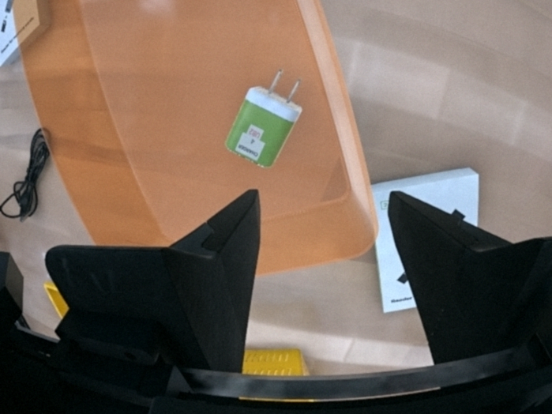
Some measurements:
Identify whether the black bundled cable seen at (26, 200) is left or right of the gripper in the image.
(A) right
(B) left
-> (B) left
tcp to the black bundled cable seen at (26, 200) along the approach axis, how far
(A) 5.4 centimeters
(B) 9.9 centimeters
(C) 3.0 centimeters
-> (B) 9.9 centimeters
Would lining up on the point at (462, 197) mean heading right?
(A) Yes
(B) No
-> (A) Yes
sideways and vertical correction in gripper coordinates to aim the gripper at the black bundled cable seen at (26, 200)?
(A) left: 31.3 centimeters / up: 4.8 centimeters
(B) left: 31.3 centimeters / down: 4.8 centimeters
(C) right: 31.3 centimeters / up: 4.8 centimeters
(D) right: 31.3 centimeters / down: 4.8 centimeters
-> (B) left: 31.3 centimeters / down: 4.8 centimeters
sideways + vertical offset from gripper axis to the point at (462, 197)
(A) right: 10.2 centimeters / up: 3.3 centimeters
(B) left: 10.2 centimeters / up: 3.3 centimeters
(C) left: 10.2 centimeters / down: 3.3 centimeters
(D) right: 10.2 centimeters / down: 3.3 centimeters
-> (D) right: 10.2 centimeters / down: 3.3 centimeters
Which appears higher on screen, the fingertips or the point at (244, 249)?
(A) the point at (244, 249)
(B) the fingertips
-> (B) the fingertips
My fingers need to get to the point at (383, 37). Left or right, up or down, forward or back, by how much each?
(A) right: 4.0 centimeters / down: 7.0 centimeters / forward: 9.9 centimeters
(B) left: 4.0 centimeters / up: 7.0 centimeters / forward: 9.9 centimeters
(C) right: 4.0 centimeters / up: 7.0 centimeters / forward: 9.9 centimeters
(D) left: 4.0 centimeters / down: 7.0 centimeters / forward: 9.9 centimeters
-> (C) right: 4.0 centimeters / up: 7.0 centimeters / forward: 9.9 centimeters
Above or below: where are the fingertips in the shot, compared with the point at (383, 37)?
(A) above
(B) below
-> (B) below
